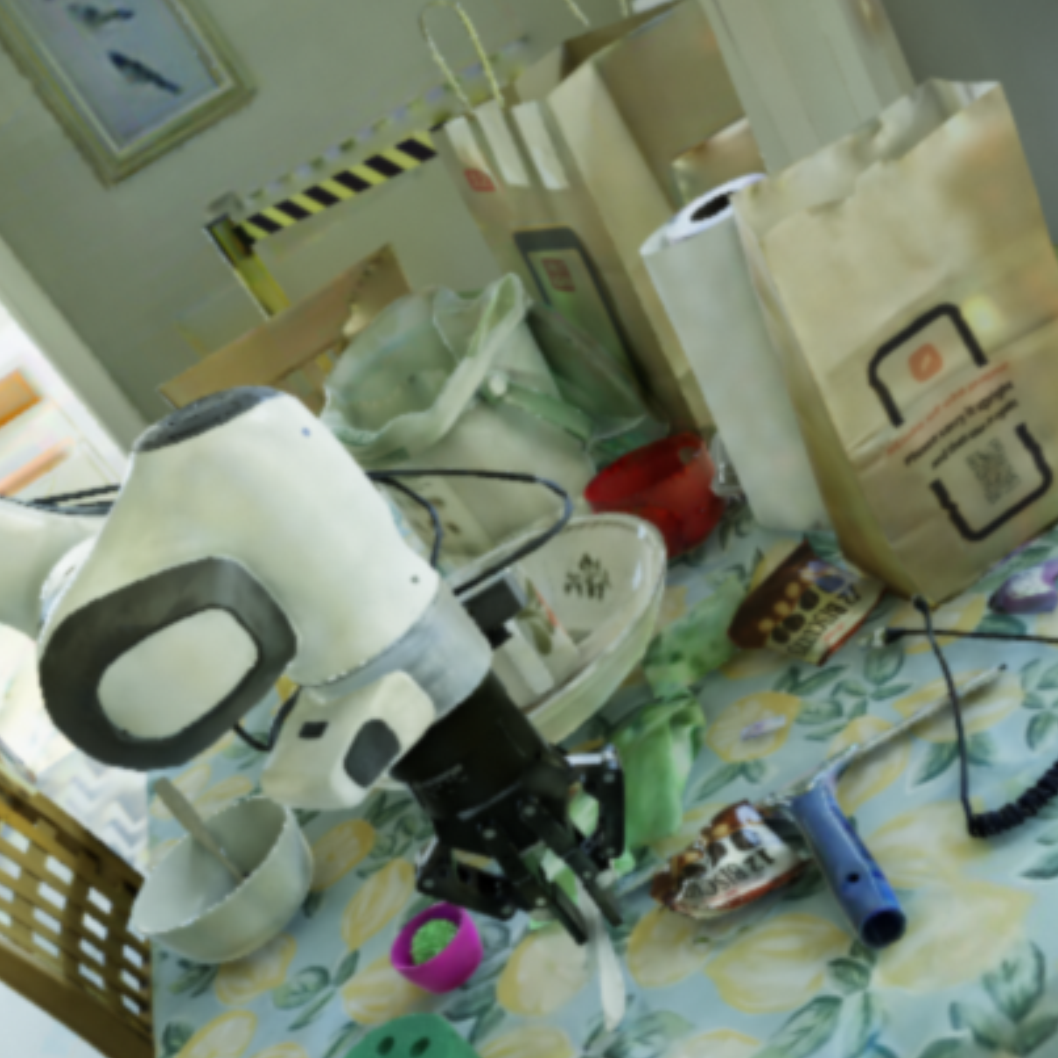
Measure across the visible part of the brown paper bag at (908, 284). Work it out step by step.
True span ≈ 31.6 cm
Edges: (857, 126), (1001, 566)
Span in the image = √((1001 − 857)² + (566 − 126)²) = 463 px
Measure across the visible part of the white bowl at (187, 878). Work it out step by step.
True span ≈ 13.2 cm
Edges: (168, 947), (296, 819)
Span in the image = √((296 − 168)² + (947 − 819)²) = 181 px
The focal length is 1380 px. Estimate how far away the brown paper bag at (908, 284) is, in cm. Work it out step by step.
Distance = focal length × true span ÷ span in the image = 1380 × 31.6 ÷ 463 = 94.2 cm
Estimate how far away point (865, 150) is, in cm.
93.8
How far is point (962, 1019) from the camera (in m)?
0.69
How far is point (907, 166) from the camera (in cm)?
82.8
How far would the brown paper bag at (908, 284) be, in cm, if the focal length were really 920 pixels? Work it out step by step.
Distance = focal length × true span ÷ span in the image = 920 × 31.6 ÷ 463 = 62.8 cm
